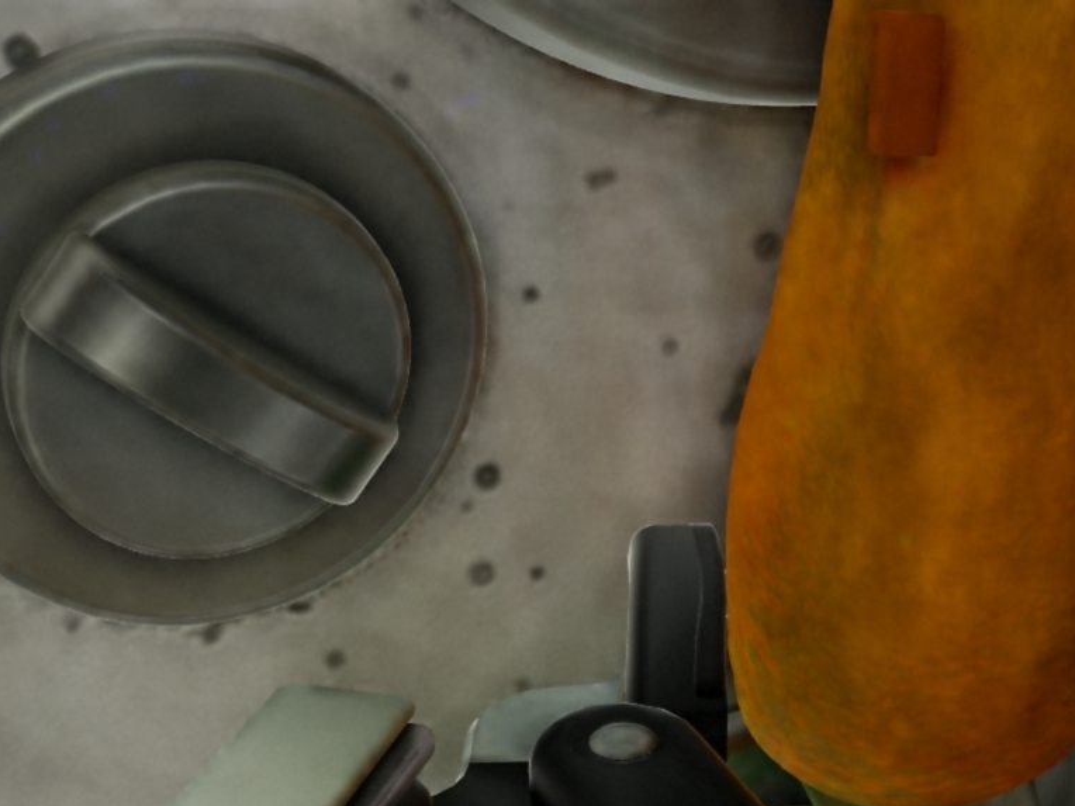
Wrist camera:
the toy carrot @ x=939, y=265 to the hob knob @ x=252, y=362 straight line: 5.6cm
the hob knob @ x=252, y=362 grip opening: 3.4cm
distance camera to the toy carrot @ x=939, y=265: 14.8cm
